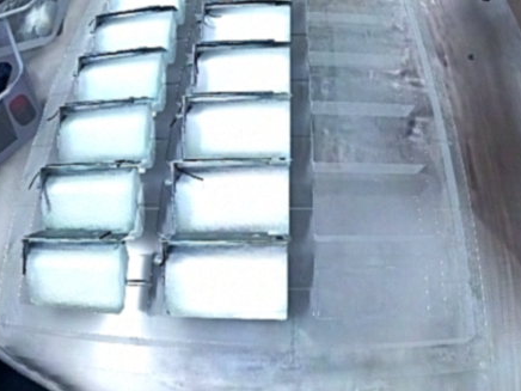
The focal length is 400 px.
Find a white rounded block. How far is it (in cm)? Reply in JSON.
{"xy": [256, 275], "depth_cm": 21.2}
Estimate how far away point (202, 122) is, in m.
0.245
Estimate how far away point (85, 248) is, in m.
0.213
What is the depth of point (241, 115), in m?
0.247
